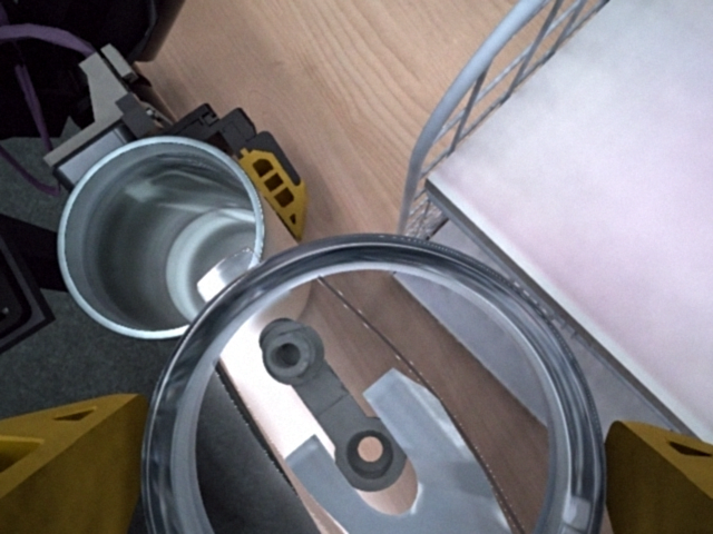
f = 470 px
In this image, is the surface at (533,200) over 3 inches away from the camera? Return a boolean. true
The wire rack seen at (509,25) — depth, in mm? 98
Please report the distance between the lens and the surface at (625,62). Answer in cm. 15.2
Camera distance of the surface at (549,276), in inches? 5.6
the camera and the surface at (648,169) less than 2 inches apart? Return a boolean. false
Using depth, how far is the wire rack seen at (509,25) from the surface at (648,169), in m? 0.078
